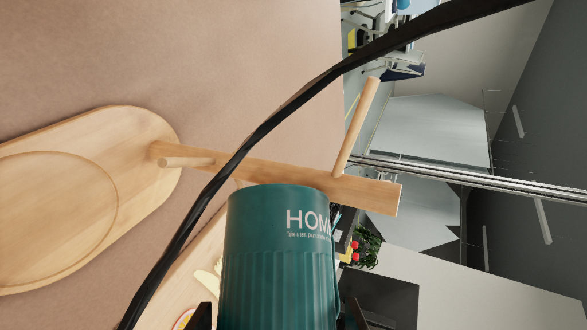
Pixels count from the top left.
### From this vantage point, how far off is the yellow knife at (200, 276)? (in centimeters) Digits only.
39.4

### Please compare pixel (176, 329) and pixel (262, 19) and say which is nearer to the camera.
pixel (176, 329)

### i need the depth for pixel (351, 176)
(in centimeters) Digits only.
19.0

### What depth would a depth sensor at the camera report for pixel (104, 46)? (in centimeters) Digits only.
24.4

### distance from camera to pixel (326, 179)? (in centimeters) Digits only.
19.2

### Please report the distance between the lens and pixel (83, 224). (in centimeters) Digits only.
24.5

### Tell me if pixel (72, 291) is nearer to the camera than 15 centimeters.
no

